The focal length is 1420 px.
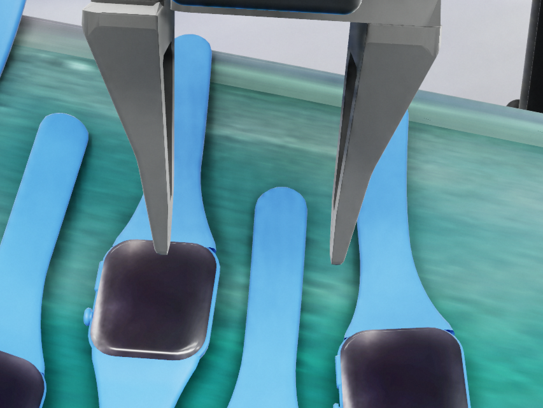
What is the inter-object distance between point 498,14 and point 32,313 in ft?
4.137

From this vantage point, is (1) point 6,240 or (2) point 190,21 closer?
(1) point 6,240

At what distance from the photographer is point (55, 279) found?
0.529 m

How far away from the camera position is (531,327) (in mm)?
505

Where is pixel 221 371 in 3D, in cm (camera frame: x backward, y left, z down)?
(-50.0, 1.7, 5.9)

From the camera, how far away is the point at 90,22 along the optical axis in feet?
1.216

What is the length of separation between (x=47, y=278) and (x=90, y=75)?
106 millimetres

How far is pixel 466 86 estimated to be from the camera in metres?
1.608

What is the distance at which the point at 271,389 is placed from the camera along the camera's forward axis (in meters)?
0.480

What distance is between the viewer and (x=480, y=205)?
0.541 meters

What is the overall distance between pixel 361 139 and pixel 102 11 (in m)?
0.078

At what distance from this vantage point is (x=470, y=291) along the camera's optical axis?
0.516m

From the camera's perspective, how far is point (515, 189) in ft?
1.791

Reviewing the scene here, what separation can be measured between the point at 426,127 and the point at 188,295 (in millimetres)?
132

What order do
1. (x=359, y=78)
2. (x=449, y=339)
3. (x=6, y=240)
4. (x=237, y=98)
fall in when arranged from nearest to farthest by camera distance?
1. (x=359, y=78)
2. (x=449, y=339)
3. (x=6, y=240)
4. (x=237, y=98)

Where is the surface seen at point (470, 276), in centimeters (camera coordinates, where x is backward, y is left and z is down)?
(-52.0, -7.3, 2.7)

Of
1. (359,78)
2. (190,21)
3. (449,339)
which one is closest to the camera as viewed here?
(359,78)

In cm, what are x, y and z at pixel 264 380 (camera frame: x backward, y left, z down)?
(-48.3, 0.2, 6.0)

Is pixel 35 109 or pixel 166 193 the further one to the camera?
pixel 35 109

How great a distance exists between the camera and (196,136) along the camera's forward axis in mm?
556

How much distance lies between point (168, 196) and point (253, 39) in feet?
4.207

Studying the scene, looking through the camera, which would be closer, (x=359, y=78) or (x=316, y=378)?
(x=359, y=78)

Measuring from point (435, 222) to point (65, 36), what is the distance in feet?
0.613
